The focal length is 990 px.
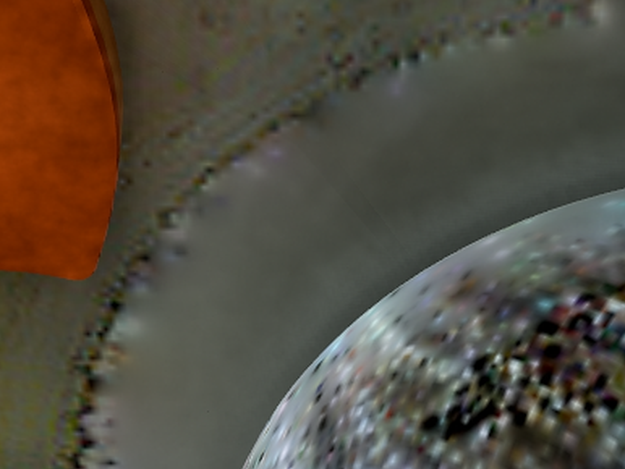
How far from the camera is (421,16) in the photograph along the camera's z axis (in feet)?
0.521

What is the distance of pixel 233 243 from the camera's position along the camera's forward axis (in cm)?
18.4

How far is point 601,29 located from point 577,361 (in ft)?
0.195

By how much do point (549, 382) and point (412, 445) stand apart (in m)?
0.021

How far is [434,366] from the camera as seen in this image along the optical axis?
5.68 inches

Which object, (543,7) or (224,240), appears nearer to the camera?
(543,7)

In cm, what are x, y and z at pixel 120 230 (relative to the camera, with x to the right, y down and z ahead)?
(-3.5, -0.1, 18.3)

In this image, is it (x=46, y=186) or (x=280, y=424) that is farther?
(x=280, y=424)

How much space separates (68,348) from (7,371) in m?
0.014

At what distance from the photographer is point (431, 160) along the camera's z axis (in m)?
0.173

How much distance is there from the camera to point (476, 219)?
0.179 m

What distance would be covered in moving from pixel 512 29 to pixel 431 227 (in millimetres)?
40

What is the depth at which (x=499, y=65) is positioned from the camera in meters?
0.163

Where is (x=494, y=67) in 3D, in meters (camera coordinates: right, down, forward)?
(0.030, -0.028, 0.163)

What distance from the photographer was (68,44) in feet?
0.465

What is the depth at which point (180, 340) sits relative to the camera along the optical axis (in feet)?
0.644

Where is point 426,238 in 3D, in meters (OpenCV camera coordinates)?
(0.021, 0.001, 0.182)

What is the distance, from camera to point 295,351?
0.197 meters

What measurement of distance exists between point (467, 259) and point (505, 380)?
3.5cm

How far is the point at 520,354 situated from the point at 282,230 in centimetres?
6.1
